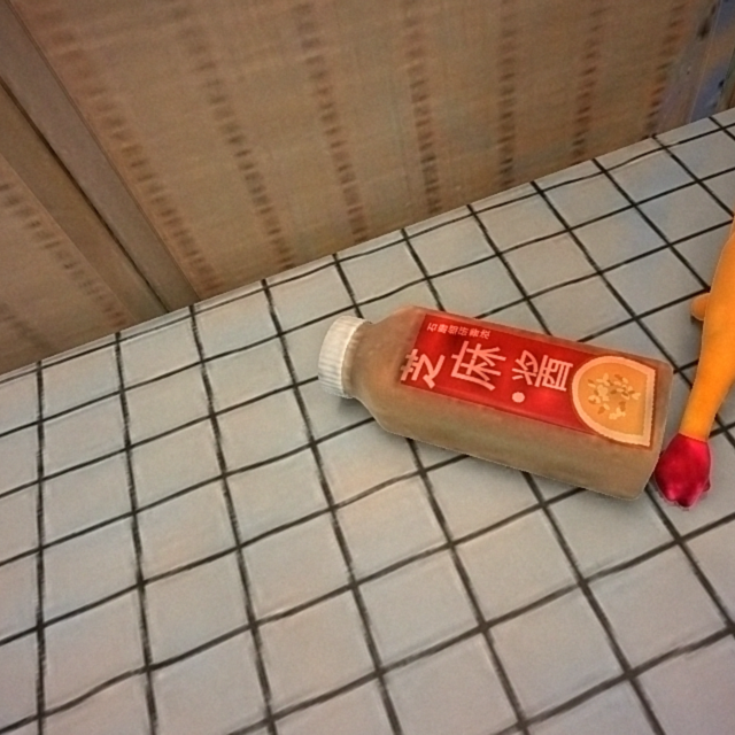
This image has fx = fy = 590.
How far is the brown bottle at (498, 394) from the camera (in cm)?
26.1
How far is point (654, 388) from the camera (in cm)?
24.7
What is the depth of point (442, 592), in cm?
26.2
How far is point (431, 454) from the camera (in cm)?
29.9
